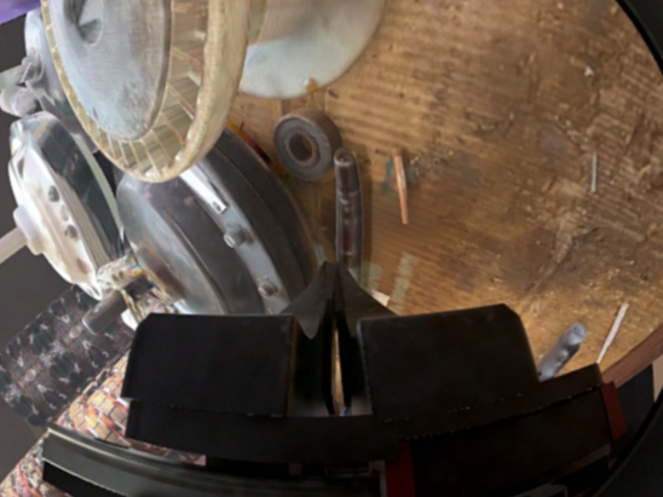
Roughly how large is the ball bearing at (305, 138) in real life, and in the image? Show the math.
Actual span ≈ 3.4 cm
Endpoints: (292, 112), (324, 175)
Span in the image = √((324 − 292)² + (175 − 112)²) = 71 px
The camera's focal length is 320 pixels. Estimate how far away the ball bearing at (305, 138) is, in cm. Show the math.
Depth = focal length × actual span ÷ span in the image = 320 × 3.4 ÷ 71 = 15.3 cm
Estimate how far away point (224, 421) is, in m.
0.027
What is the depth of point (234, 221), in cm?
14.3
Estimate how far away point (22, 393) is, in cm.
20.9
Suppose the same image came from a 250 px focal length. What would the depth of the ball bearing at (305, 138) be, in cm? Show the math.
Depth = focal length × actual span ÷ span in the image = 250 × 3.4 ÷ 71 = 12.0 cm
